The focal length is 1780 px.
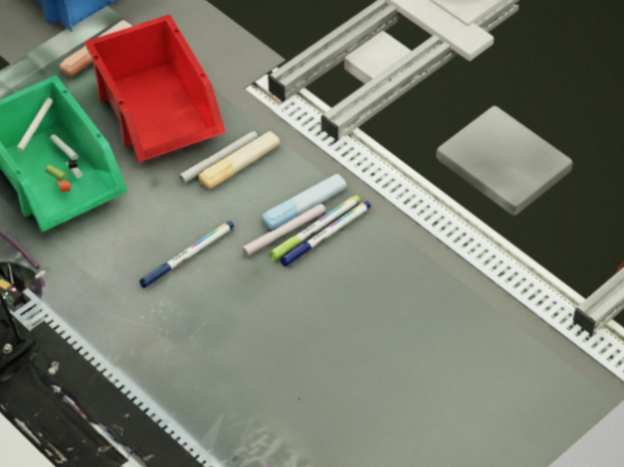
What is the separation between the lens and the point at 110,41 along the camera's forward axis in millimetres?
2313

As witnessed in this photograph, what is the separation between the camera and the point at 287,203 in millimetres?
2210

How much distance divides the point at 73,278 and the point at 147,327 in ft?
0.394

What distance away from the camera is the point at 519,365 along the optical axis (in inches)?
81.78

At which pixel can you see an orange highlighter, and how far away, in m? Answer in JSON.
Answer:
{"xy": [254, 147], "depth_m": 2.274}

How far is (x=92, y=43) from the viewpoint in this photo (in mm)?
2303

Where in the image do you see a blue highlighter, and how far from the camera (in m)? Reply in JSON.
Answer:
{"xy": [334, 182], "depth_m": 2.237}

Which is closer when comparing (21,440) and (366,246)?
(21,440)

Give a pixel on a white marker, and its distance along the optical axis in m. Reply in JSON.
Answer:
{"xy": [344, 219], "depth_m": 2.203}

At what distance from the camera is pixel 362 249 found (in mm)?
2187

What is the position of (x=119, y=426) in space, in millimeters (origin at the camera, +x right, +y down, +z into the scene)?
(-219, 221, 2029)

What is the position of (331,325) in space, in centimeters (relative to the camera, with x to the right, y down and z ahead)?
(2.4, 10.9, 211.5)

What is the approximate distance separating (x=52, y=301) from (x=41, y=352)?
0.244ft

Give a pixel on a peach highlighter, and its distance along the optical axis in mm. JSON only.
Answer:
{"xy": [75, 65], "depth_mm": 2368}

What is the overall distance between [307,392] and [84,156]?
460 millimetres

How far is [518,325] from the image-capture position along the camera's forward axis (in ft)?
6.932

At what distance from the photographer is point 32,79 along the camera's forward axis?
7.785 ft

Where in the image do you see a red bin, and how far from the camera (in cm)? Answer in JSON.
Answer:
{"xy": [161, 68], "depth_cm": 238.0}

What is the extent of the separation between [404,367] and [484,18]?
564mm

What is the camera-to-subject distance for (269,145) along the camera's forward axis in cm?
227.8

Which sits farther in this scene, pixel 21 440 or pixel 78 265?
pixel 78 265

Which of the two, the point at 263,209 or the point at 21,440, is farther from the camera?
the point at 263,209
